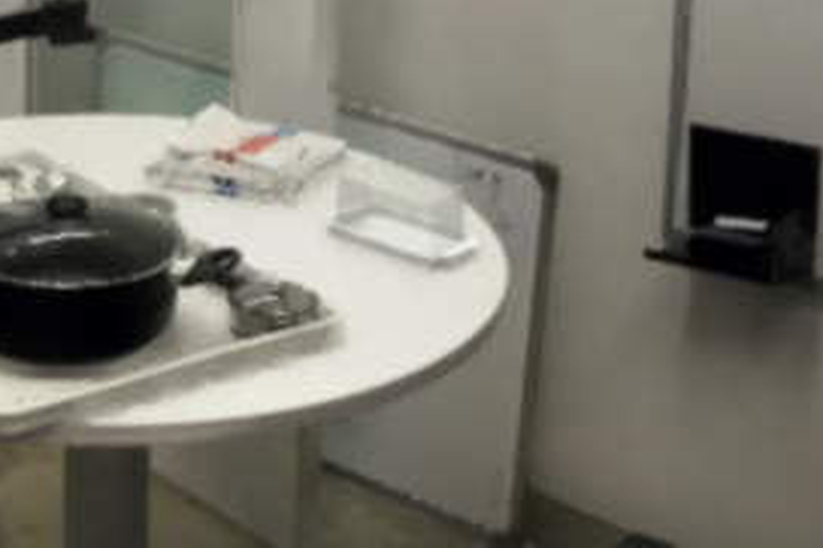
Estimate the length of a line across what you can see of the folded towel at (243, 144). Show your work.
True size: about 16.6 cm
Opposite edges: (172, 133), (305, 154)
Apparent size = sqrt((305 - 172)^2 + (154 - 133)^2) = 135 px
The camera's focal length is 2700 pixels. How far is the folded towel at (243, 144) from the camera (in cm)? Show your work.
Distance = focal length * true size / apparent size = 2700 * 16.6 / 135 = 332.0 cm
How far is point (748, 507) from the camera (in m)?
3.636
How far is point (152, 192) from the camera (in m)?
3.268
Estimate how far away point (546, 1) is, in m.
3.726
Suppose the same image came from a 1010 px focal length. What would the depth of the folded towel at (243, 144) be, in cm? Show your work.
Distance = focal length * true size / apparent size = 1010 * 16.6 / 135 = 124.2 cm
